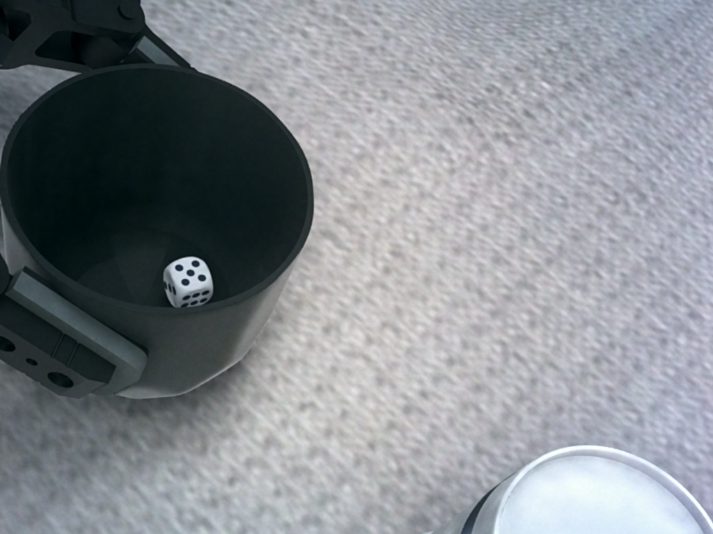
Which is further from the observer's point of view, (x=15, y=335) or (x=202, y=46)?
(x=202, y=46)

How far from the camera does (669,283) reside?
0.396 metres

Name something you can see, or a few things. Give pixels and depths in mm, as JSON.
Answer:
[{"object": "white die", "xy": [182, 284], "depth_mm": 326}]

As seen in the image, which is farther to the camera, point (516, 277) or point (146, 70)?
point (516, 277)

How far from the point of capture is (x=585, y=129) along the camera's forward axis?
425 millimetres

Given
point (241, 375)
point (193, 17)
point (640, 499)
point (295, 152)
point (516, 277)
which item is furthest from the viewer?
point (193, 17)

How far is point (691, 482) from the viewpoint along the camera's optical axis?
0.352 meters

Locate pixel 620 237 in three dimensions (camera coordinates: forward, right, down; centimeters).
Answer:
(40.1, 9.0, -1.0)

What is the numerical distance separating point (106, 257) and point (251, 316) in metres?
0.076

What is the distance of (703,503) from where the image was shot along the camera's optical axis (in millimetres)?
349

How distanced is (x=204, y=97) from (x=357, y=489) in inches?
4.52

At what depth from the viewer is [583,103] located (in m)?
0.431

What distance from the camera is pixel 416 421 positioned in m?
0.342

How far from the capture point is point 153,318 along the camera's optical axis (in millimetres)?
266

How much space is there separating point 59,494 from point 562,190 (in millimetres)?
199

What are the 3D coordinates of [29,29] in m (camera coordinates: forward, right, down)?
(0.294, -0.082, -0.059)

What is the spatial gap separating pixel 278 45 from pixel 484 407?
150 millimetres

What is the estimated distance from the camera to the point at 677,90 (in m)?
0.450
